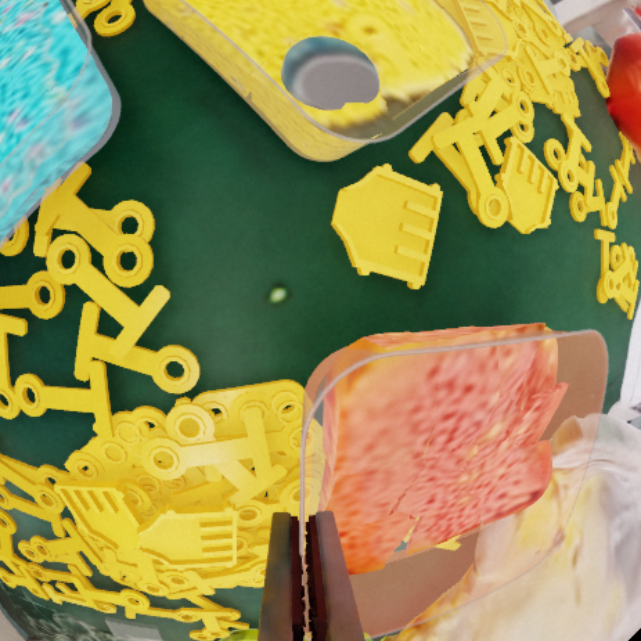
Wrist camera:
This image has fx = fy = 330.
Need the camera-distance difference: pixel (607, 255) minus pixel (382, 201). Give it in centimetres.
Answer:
5.1 centimetres
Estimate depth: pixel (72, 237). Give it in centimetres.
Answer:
10.0 centimetres
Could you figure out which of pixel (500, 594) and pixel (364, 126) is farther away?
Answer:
pixel (500, 594)
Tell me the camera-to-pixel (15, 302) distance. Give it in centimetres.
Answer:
9.7 centimetres
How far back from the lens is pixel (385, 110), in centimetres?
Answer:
9.3 centimetres
